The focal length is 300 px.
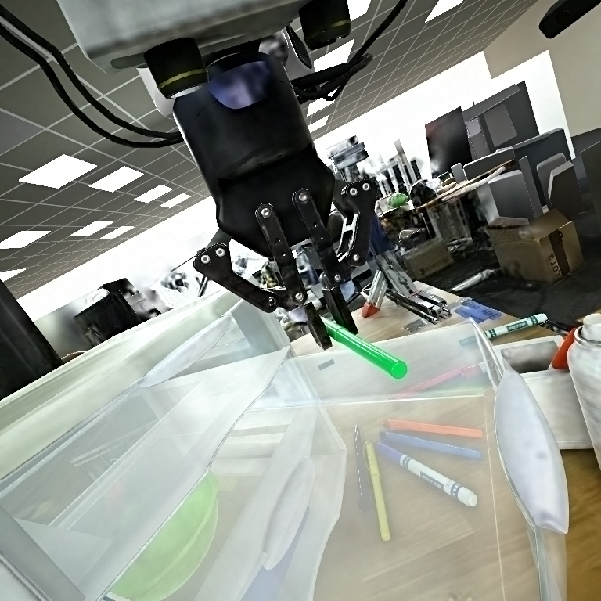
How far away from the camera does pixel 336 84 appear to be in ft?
0.652

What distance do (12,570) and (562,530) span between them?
0.219 meters

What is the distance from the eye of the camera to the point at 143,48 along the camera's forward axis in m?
0.101

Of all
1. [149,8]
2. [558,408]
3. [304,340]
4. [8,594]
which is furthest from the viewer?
[304,340]

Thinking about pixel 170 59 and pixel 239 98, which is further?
pixel 239 98

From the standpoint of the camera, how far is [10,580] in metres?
0.132

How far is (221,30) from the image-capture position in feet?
0.368

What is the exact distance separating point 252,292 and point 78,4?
0.451 feet

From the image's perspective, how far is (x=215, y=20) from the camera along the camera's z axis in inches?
3.94

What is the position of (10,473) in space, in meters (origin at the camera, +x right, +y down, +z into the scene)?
(-0.130, 0.078, 0.136)

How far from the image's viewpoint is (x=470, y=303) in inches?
26.94

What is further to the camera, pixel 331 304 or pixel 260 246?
pixel 331 304

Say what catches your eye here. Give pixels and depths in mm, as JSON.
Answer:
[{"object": "green pen", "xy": [357, 345], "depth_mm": 179}, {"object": "white marker", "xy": [538, 318], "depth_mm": 508}]

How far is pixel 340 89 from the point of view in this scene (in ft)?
0.900

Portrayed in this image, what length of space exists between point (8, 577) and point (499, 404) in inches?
9.46

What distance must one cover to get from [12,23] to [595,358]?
1.336ft

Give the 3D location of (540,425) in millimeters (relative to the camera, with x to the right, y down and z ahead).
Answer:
(109, 57, 138)

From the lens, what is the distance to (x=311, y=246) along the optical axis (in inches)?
8.05
